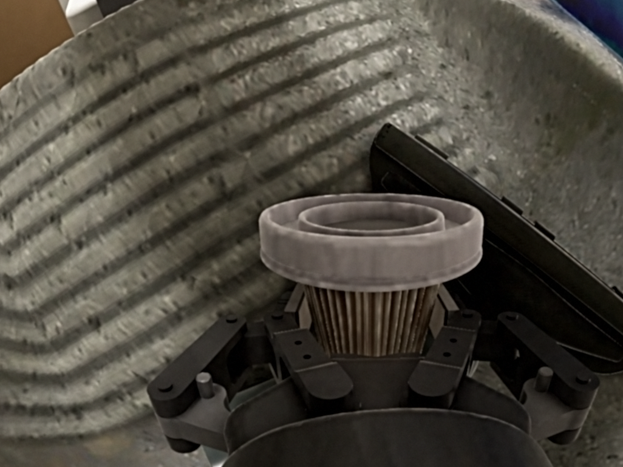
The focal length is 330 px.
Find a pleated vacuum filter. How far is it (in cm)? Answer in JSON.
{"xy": [364, 244], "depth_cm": 10.3}
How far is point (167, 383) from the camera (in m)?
0.075
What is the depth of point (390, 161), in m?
0.206
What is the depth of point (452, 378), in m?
0.077
